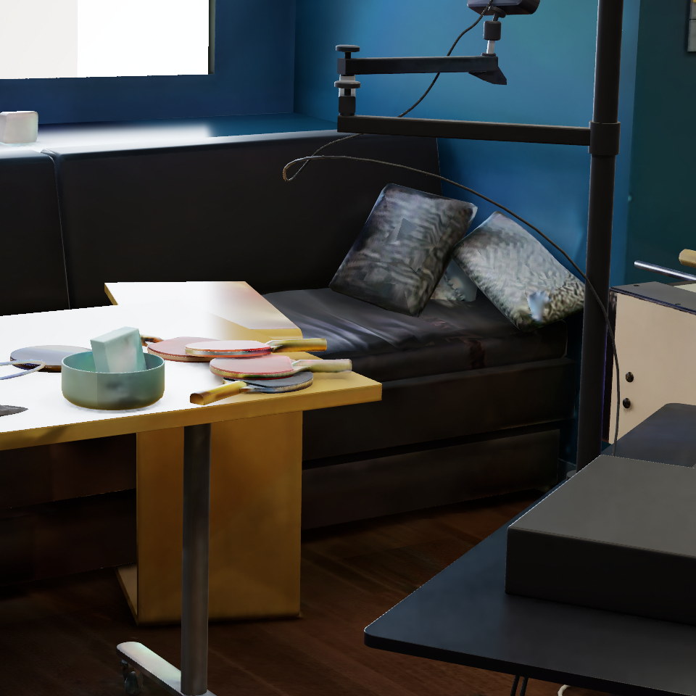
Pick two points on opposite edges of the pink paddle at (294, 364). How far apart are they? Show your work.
Actual span ≈ 24.4 cm
Opposite edges: (209, 369), (351, 362)
Span in the image = sqrt((351 - 209)^2 + (369 - 362)^2) = 142 px
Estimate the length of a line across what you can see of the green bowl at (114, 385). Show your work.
Actual span ≈ 16.5 cm
Opposite edges: (61, 379), (165, 382)
Span in the image = sqrt((165 - 61)^2 + (382 - 379)^2) = 104 px
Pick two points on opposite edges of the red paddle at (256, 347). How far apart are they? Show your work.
Actual span ≈ 25.6 cm
Opposite edges: (185, 350), (326, 346)
Span in the image = sqrt((326 - 185)^2 + (350 - 346)^2) = 141 px
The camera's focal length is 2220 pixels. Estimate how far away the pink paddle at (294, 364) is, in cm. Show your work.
Depth = focal length * actual span / span in the image = 2220 * 24.4 / 142 = 381.5 cm
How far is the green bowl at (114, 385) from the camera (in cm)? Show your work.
Depth = focal length * actual span / span in the image = 2220 * 16.5 / 104 = 352.2 cm
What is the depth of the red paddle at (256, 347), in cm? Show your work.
Depth = focal length * actual span / span in the image = 2220 * 25.6 / 141 = 403.1 cm
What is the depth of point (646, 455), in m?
3.35
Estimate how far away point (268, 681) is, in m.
4.51
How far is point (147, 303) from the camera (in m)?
4.34
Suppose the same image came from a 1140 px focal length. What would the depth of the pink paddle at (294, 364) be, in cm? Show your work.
Depth = focal length * actual span / span in the image = 1140 * 24.4 / 142 = 195.9 cm
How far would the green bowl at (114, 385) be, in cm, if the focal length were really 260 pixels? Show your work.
Depth = focal length * actual span / span in the image = 260 * 16.5 / 104 = 41.2 cm
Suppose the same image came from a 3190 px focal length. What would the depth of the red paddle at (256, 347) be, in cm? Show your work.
Depth = focal length * actual span / span in the image = 3190 * 25.6 / 141 = 579.2 cm
